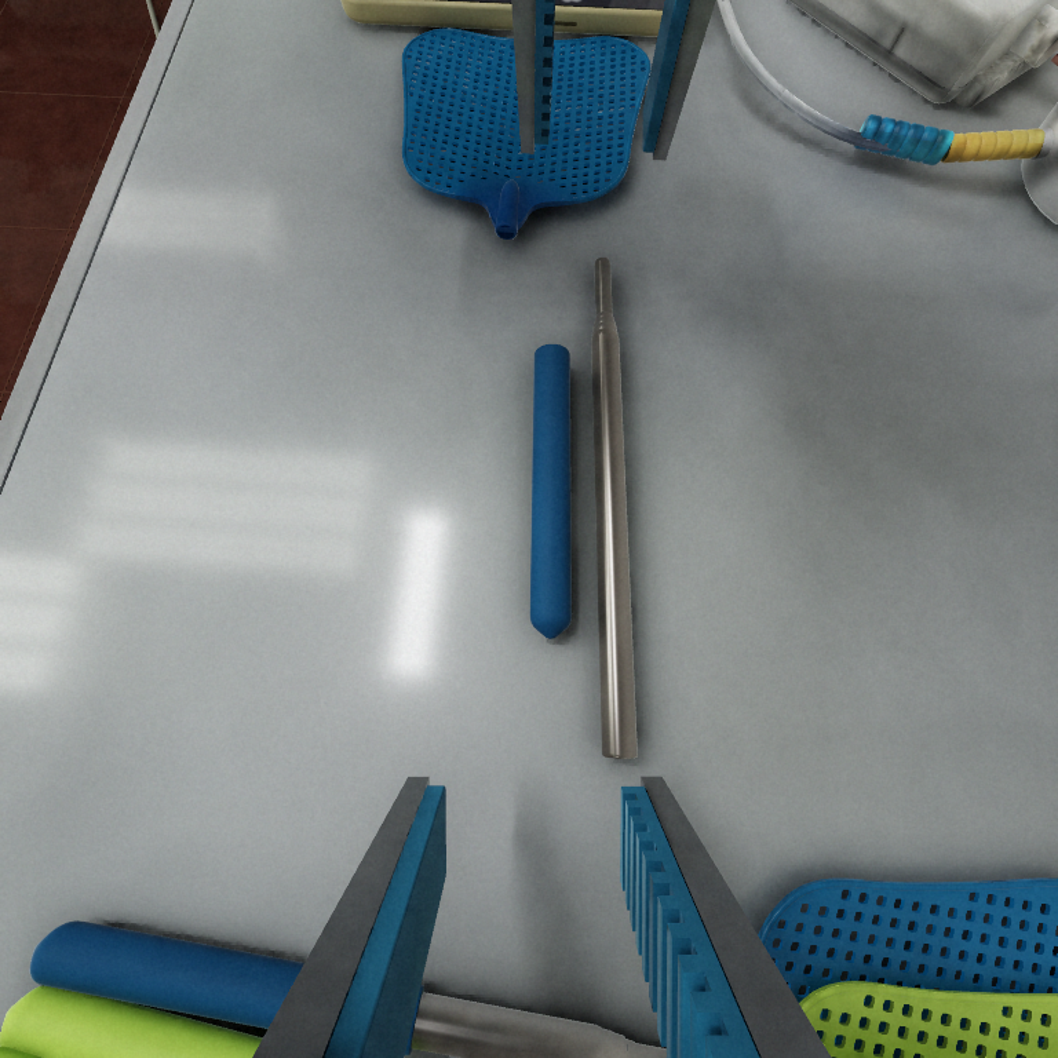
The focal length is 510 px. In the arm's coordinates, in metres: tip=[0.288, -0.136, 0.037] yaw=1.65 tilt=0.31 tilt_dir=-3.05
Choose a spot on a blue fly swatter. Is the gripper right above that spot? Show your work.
Blue fly swatter: at (812, 894)
Spot straight below the gripper: (533, 767)
Error right in the picture ≈ 0.071 m
Error up in the picture ≈ -0.029 m
Picture right, in the arm's axes = (cos(yaw), sin(yaw)) = (cos(1.65), sin(1.65)) = (-0.079, 0.997)
Picture up, in the arm's axes = (-sin(yaw), cos(yaw)) = (-0.997, -0.079)
Move = error right × picture right + error up × picture up = 0.071 × (-0.079, 0.997) + (-0.029) × (-0.997, -0.079) = (0.023, 0.073) m
Target = tip + move = (0.288, -0.136) + (0.023, 0.073) = (0.311, -0.063) m
Length of the move = √(0.023² + 0.073²) = 0.077 m
Lined up (within 0.02 m)? 0.077 ≥ 0.02, so no
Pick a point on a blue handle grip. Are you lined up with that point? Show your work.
Blue handle grip: at (550, 390)
Spot straight below the gripper: (533, 767)
Error right in the picture ≈ 0.006 m
Error up in the picture ≈ 0.113 m
Picture right, in the arm's axes = (cos(yaw), sin(yaw)) = (cos(1.65), sin(1.65)) = (-0.079, 0.997)
Picture up, in the arm's axes = (-sin(yaw), cos(yaw)) = (-0.997, -0.079)
Move = error right × picture right + error up × picture up = 0.006 × (-0.079, 0.997) + 0.113 × (-0.997, -0.079) = (-0.113, -0.003) m
Target = tip + move = (0.288, -0.136) + (-0.113, -0.003) = (0.175, -0.139) m
Length of the move = √((-0.113)² + (-0.003)²) = 0.113 m
Lined up (within 0.02 m)? 0.113 ≥ 0.02, so no
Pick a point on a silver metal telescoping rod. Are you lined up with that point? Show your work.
Silver metal telescoping rod: at (624, 726)
Spot straight below the gripper: (533, 767)
Error right in the picture ≈ 0.025 m
Error up in the picture ≈ 0.011 m
Picture right, in the arm's axes = (cos(yaw), sin(yaw)) = (cos(1.65), sin(1.65)) = (-0.079, 0.997)
Picture up, in the arm's axes = (-sin(yaw), cos(yaw)) = (-0.997, -0.079)
Move = error right × picture right + error up × picture up = 0.025 × (-0.079, 0.997) + 0.011 × (-0.997, -0.079) = (-0.013, 0.024) m
Target = tip + move = (0.288, -0.136) + (-0.013, 0.024) = (0.275, -0.112) m
Length of the move = √((-0.013)² + 0.024²) = 0.027 m
Lined up (within 0.02 m)? 0.027 ≥ 0.02, so no
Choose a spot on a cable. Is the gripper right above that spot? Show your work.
Cable: at (1003, 148)
Spot straight below the gripper: (533, 767)
Error right in the picture ≈ 0.173 m
Error up in the picture ≈ 0.211 m
Picture right, in the arm's axes = (cos(yaw), sin(yaw)) = (cos(1.65), sin(1.65)) = (-0.079, 0.997)
Picture up, in the arm's axes = (-sin(yaw), cos(yaw)) = (-0.997, -0.079)
Move = error right × picture right + error up × picture up = 0.173 × (-0.079, 0.997) + 0.211 × (-0.997, -0.079) = (-0.224, 0.156) m
Target = tip + move = (0.288, -0.136) + (-0.224, 0.156) = (0.064, 0.020) m
Length of the move = √((-0.224)² + 0.156²) = 0.273 m
Lined up (within 0.02 m)? 0.273 ≥ 0.02, so no
